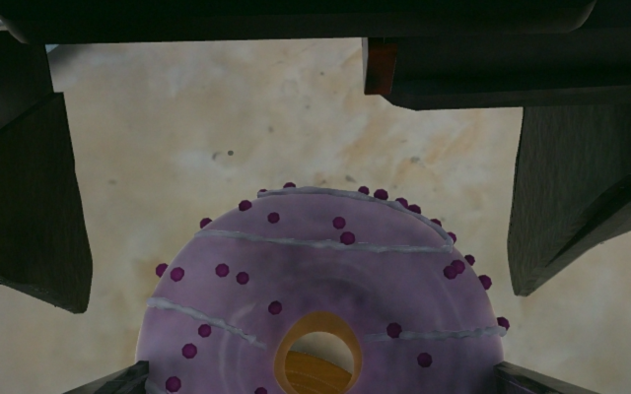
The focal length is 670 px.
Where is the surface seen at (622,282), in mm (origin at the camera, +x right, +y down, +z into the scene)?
(120, 33, 262)

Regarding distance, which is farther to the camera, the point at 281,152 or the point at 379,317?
the point at 281,152

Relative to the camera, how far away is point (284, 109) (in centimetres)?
29.3

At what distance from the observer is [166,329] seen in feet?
0.378

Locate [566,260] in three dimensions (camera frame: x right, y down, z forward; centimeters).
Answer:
(4.6, 1.2, 12.4)

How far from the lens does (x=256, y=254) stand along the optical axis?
11.9 cm

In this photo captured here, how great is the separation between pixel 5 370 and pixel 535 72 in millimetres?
242

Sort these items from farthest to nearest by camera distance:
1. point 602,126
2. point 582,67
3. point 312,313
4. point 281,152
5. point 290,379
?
point 281,152, point 290,379, point 312,313, point 602,126, point 582,67

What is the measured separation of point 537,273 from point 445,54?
79 mm

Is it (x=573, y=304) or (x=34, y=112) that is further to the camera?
(x=573, y=304)

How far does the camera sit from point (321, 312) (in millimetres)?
122

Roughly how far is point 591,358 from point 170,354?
191 millimetres

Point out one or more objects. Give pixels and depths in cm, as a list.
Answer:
- purple donut (399, 302): 11.5 cm

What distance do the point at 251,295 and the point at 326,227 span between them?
0.018 meters

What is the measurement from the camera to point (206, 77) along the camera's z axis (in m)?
0.300

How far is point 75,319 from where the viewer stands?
0.257 m

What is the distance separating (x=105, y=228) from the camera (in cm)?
27.2

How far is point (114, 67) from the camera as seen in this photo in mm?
302
